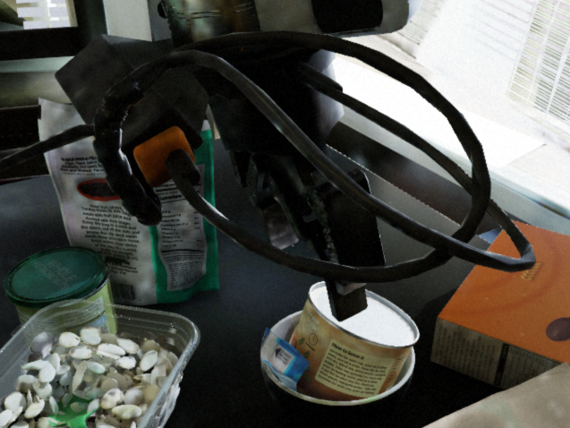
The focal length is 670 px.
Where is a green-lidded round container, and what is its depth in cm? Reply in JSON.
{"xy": [32, 286], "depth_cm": 57.4}
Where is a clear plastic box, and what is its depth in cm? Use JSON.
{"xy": [184, 336], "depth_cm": 52.5}
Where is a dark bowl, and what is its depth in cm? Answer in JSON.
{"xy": [356, 415], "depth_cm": 46.1}
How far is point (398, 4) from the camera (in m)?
0.284
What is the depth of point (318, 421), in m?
0.469
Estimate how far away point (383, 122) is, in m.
0.283
